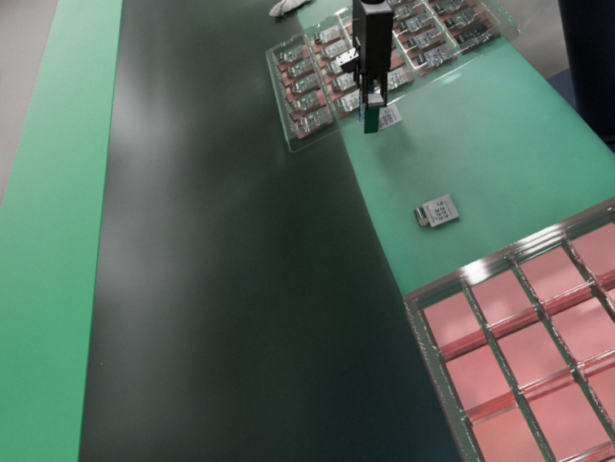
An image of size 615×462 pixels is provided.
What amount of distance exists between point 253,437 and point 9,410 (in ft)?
1.732

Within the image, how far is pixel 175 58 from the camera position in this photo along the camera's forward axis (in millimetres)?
1680

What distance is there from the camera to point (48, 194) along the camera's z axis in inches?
59.71

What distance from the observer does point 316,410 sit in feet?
2.558

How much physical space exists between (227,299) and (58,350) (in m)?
0.364

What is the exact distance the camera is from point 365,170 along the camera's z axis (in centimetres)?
102.9

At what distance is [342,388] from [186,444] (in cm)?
24.7

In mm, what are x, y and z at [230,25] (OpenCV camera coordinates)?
(-207, -555, 1650)

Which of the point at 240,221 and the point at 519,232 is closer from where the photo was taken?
the point at 519,232

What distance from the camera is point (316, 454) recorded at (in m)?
0.741

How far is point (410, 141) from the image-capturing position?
40.19 inches

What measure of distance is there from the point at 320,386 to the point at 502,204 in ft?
1.200

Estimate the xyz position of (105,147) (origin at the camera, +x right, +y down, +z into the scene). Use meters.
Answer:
(-0.506, -0.209, 1.535)

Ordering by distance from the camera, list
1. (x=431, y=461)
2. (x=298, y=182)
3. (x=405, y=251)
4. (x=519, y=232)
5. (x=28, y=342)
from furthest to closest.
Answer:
1. (x=28, y=342)
2. (x=298, y=182)
3. (x=405, y=251)
4. (x=519, y=232)
5. (x=431, y=461)

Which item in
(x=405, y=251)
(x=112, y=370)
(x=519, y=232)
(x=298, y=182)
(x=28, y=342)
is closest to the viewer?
(x=519, y=232)

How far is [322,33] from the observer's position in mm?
1366

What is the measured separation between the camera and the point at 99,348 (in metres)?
1.063

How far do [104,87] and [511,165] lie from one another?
129.8 centimetres

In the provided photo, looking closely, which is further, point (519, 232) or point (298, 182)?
point (298, 182)

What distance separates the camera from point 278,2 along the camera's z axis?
160.5cm

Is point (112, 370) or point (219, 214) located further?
point (219, 214)

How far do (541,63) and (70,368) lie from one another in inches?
70.69

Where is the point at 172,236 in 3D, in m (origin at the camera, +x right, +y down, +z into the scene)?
(-0.261, 0.011, 1.172)
